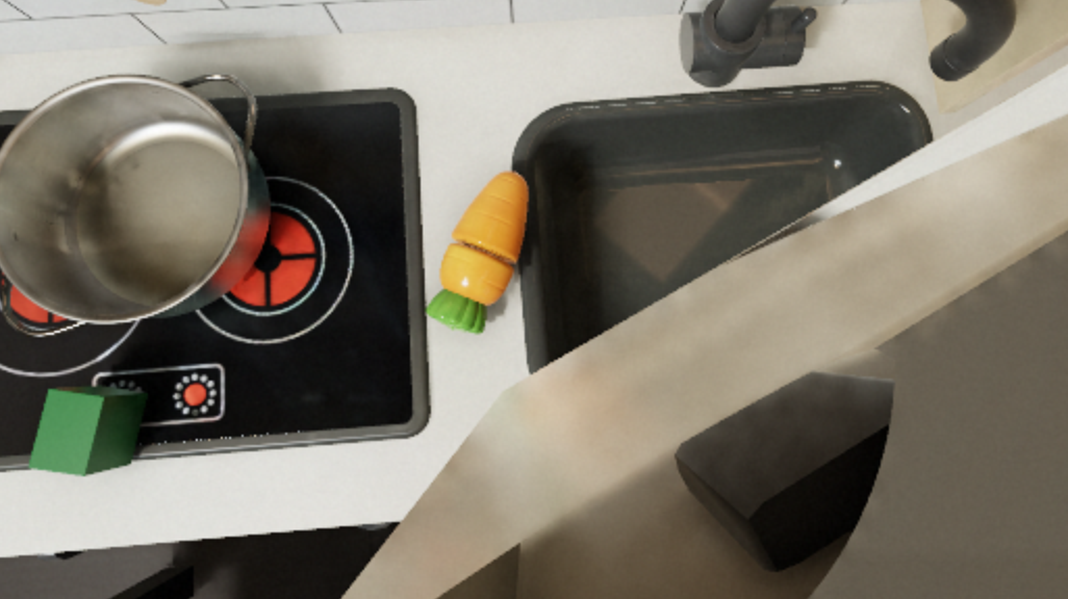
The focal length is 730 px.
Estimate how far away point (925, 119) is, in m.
0.42
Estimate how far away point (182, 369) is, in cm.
38.3
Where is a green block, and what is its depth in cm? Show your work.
Location: (73, 414)
Edges: (81, 475), (95, 384)
Apparent span = √((95 − 81)² + (475 − 384)²) = 92 px
Physical span ≈ 4.5 cm
Depth = focal length × physical span ÷ apparent span = 730 × 4.5 ÷ 92 = 35.7 cm
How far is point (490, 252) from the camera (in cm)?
37.5
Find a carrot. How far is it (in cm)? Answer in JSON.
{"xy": [481, 227], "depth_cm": 36.9}
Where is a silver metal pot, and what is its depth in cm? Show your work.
Location: (71, 223)
Edges: (105, 74), (146, 318)
Apparent span = √((146 − 105)² + (318 − 74)²) = 247 px
Physical span ≈ 12.1 cm
Depth = focal length × physical span ÷ apparent span = 730 × 12.1 ÷ 247 = 35.8 cm
